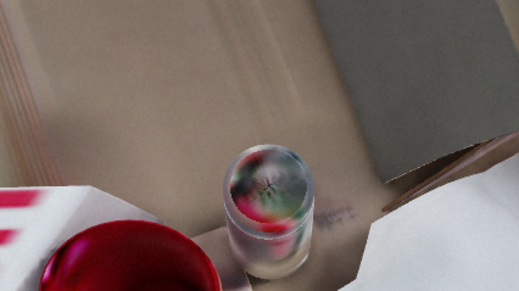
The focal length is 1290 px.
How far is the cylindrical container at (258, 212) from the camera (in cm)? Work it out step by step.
Actual size ~ 5.6 cm
Edges: (225, 212), (313, 212)
Apparent size = 313 - 225 = 88 px
Depth = focal length * actual size / apparent size = 1290 * 5.6 / 88 = 82.1 cm
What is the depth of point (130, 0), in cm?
101.3
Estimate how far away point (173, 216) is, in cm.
95.5
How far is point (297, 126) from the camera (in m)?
0.979
